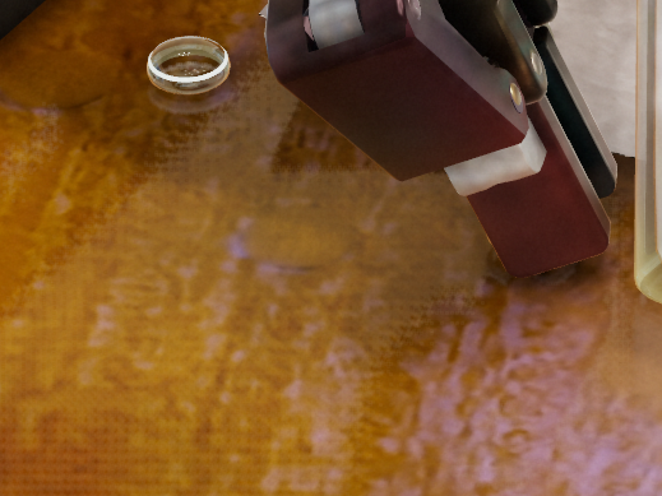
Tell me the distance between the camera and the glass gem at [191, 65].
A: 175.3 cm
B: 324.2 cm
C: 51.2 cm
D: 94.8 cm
D
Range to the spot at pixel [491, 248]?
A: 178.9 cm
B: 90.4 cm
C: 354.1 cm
B
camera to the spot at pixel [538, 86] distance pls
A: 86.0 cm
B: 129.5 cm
A
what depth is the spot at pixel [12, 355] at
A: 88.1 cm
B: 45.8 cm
A
